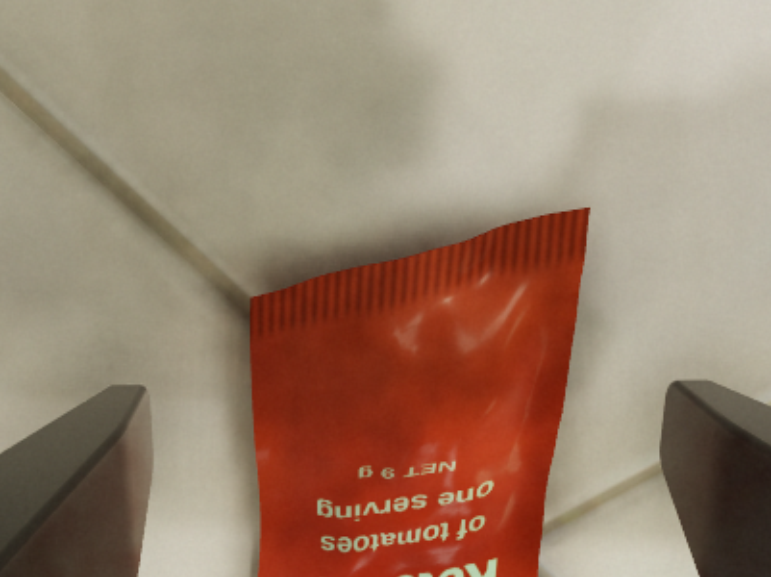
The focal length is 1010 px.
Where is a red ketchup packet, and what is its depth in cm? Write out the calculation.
Pixel: (450, 418)
Opposite edges: (254, 414), (561, 414)
Size in pixels = 561 − 254 = 307 px
Physical size ≈ 3.5 cm
Depth = focal length × physical size ÷ size in pixels = 1010 × 3.5 ÷ 307 = 11.5 cm
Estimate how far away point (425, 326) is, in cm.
10.9
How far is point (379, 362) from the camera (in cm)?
11.0
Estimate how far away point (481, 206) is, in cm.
10.6
